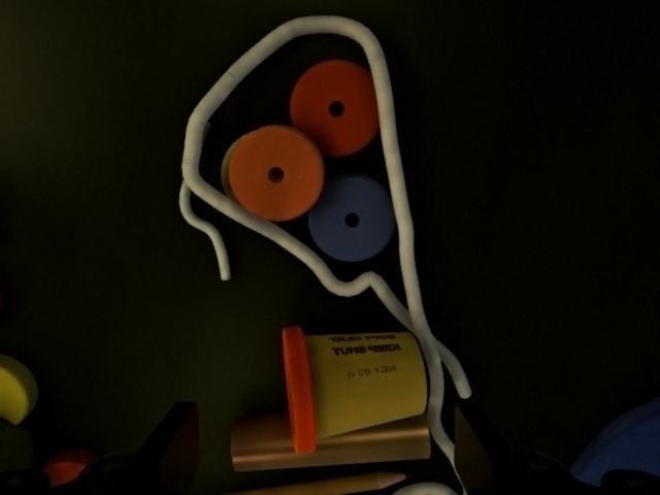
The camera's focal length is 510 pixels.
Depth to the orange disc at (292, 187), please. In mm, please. Close to 196 millimeters.
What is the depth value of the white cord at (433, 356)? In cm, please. That's 22.0 centimeters.
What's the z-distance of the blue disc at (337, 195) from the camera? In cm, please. The camera is 20.8 centimeters from the blue disc at (337, 195).
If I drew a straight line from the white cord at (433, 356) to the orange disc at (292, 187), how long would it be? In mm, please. Just about 95 millimeters.
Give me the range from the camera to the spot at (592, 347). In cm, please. 24.0 centimeters, roughly.
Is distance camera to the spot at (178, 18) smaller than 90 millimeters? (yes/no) no
